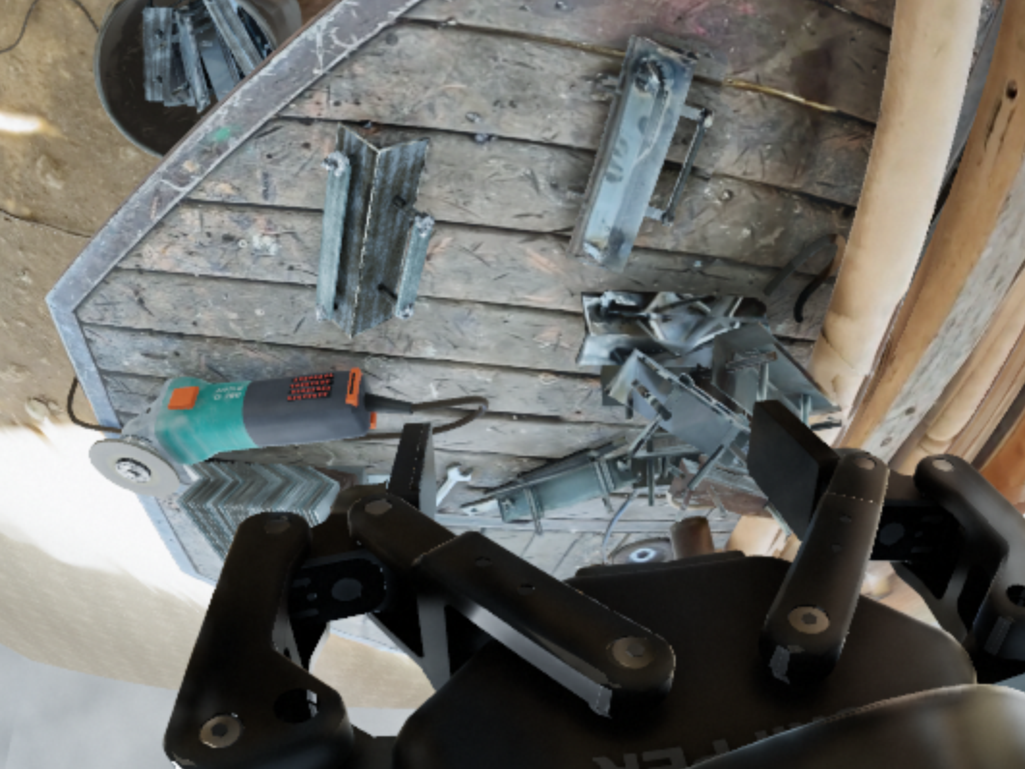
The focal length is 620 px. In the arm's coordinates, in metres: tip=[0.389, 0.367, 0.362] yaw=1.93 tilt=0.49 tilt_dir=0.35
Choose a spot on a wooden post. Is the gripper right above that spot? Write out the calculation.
Wooden post: at (848, 358)
Going straight down, the gripper lands at: (514, 56)
Gap right in the image ~ 0.303 m
Gap up in the image ~ -0.243 m
Image right, in the arm's axes = (cos(yaw), sin(yaw)) = (cos(1.93), sin(1.93)) = (-0.352, 0.936)
Image up, in the arm's axes = (-sin(yaw), cos(yaw)) = (-0.936, -0.352)
Move = gap right * image right + gap up * image up = 0.303 * (-0.352, 0.936) + (-0.243) * (-0.936, -0.352) = (0.121, 0.369) m
Goal = tip + move = (0.389, 0.367) + (0.121, 0.369) = (0.510, 0.736) m
Length of the move = sqrt(0.121**2 + 0.369**2) = 0.388 m
Lined up (within 0.02 m)? 0.388 >= 0.02, so no
